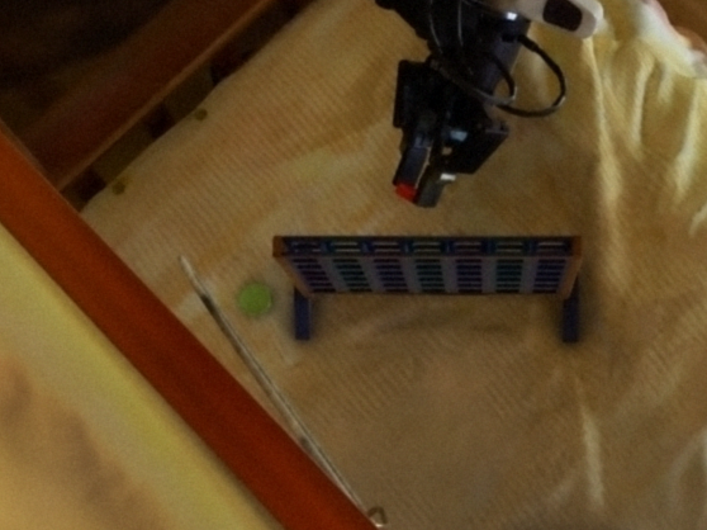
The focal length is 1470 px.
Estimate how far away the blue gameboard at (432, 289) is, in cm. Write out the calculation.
Real span ≈ 26.9 cm
Opposite edges: (294, 289), (578, 289)
Span in pixels = 578 − 294 = 284 px
Depth = focal length × real span / span in pixels = 1470 × 26.9 / 284 = 139.2 cm
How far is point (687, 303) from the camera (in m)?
1.380
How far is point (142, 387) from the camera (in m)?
0.570
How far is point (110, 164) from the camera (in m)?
2.429
